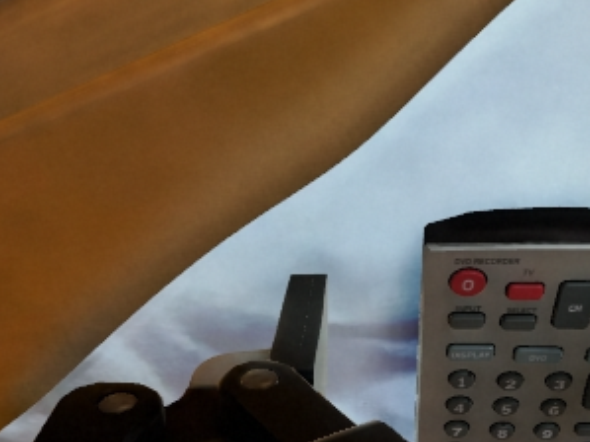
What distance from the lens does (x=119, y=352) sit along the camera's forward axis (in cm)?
18.9

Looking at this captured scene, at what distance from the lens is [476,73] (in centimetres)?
12.8

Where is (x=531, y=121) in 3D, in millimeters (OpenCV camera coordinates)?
(38, -16, 135)

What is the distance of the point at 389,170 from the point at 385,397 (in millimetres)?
81

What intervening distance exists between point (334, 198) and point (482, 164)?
1.03 inches

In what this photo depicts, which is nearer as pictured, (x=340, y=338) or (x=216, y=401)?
(x=216, y=401)

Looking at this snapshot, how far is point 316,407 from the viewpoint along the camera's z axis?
110mm

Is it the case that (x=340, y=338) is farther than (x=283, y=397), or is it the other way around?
(x=340, y=338)

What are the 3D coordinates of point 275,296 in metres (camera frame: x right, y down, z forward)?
(-0.004, 0.015, 0.172)

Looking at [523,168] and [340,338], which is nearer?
[523,168]

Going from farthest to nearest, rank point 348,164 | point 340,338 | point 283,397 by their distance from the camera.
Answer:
1. point 340,338
2. point 348,164
3. point 283,397

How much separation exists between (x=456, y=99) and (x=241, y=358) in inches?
2.09

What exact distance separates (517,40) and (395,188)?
3.5 cm

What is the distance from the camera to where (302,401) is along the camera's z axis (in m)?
0.111

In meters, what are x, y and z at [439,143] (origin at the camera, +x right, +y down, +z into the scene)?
(0.024, -0.013, 0.138)

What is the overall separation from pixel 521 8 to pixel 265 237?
2.48 inches

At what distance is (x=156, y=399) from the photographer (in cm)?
11.4

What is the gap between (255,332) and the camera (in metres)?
0.185

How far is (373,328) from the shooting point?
0.180 meters

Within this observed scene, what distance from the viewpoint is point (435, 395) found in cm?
18.1

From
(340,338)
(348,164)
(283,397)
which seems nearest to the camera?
(283,397)

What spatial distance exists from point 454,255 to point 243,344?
58 millimetres

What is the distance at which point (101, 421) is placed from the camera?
0.358 feet
